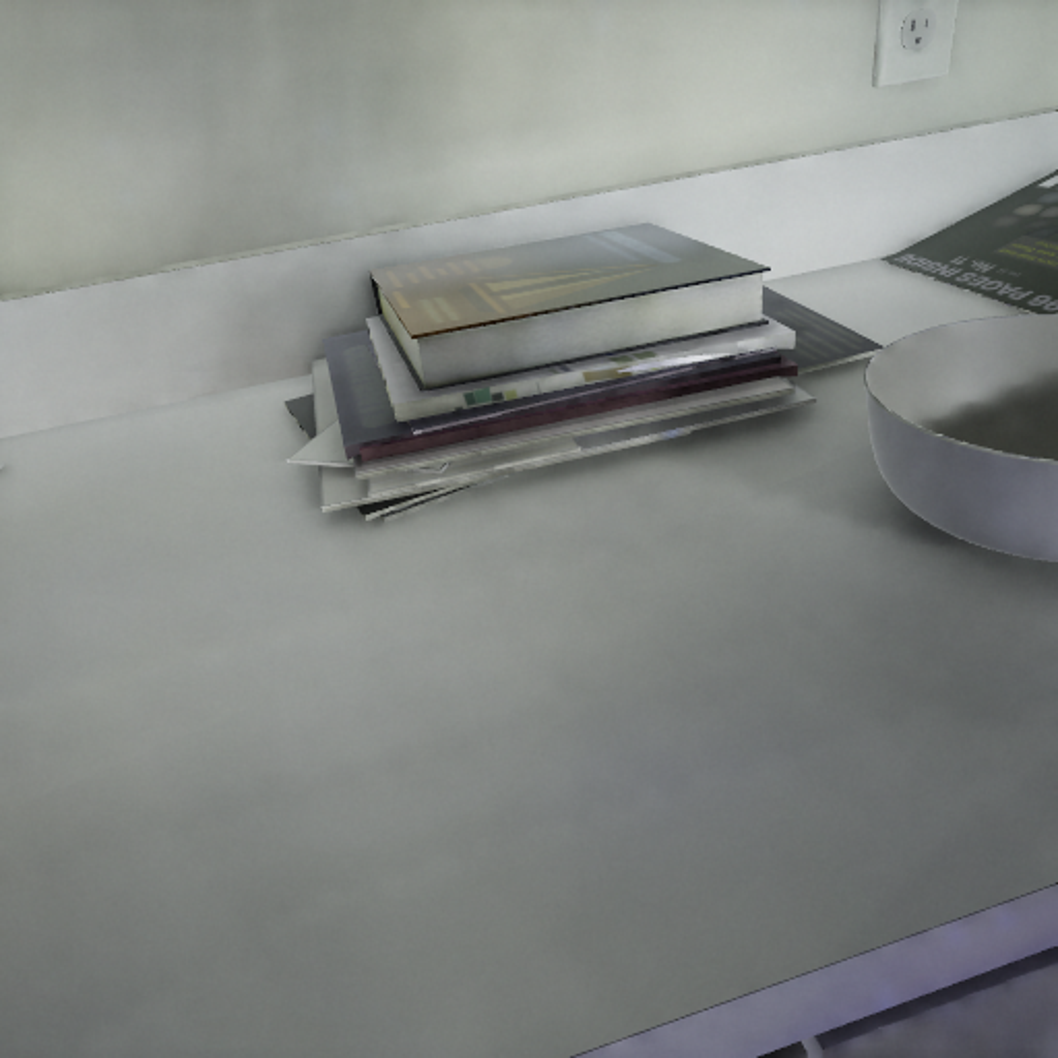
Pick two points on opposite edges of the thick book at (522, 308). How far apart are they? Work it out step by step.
Physical size ≈ 26.4 cm
Endpoints: (387, 332), (770, 266)
Size in pixels = sqrt((770 - 387)^2 + (332 - 266)^2) = 389 px
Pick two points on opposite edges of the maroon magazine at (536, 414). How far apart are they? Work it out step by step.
Physical size ≈ 27.7 cm
Endpoints: (359, 450), (795, 363)
Size in pixels = sqrt((795 - 359)^2 + (450 - 363)^2) = 445 px
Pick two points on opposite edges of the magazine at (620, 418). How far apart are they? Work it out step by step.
Physical size ≈ 27.1 cm
Endpoints: (355, 467), (795, 386)
Size in pixels = sqrt((795 - 355)^2 + (467 - 386)^2) = 447 px
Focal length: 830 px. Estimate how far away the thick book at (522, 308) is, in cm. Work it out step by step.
Distance = focal length * physical size / size in pixels = 830 * 26.4 / 389 = 56.3 cm
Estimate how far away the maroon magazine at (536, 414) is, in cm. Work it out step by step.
Distance = focal length * physical size / size in pixels = 830 * 27.7 / 445 = 51.7 cm
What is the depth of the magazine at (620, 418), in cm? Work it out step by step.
Distance = focal length * physical size / size in pixels = 830 * 27.1 / 447 = 50.3 cm
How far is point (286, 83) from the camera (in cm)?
60.7
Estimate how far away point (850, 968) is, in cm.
24.0
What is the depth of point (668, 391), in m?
0.513
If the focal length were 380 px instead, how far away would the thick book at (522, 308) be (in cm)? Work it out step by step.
Distance = focal length * physical size / size in pixels = 380 * 26.4 / 389 = 25.8 cm
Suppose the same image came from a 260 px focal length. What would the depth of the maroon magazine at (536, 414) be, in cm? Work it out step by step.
Distance = focal length * physical size / size in pixels = 260 * 27.7 / 445 = 16.2 cm
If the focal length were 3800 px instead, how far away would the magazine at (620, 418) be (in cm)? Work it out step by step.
Distance = focal length * physical size / size in pixels = 3800 * 27.1 / 447 = 230.4 cm
